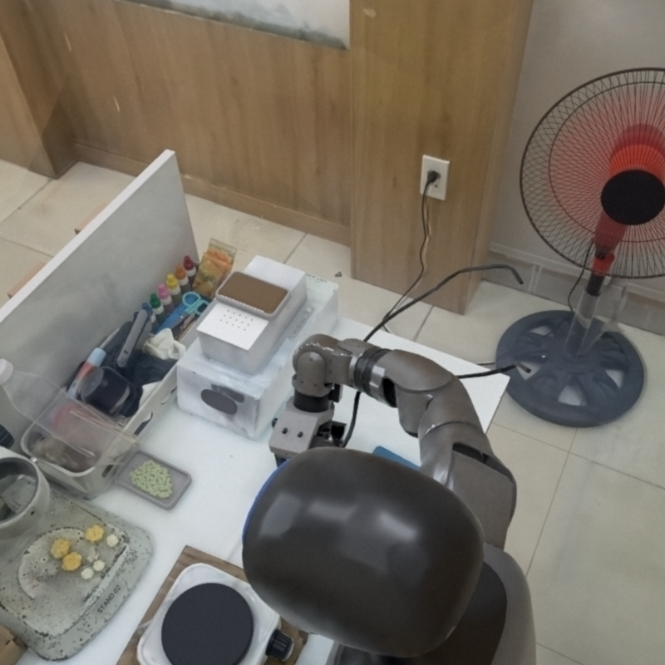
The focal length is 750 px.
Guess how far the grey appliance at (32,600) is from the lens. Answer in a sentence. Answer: It's 36.3 inches away.
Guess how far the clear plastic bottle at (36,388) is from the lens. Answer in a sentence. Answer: It's 37.0 inches away.
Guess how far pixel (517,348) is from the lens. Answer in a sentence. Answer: It's 80.9 inches away.
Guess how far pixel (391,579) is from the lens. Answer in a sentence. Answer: It's 15.8 inches away.
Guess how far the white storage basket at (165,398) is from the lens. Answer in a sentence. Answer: It's 43.5 inches away.
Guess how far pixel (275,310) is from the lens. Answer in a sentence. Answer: It's 40.9 inches away.
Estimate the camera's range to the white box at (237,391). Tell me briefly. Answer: Around 41.0 inches.
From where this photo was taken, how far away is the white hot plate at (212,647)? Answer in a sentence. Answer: I'd estimate 33.1 inches.
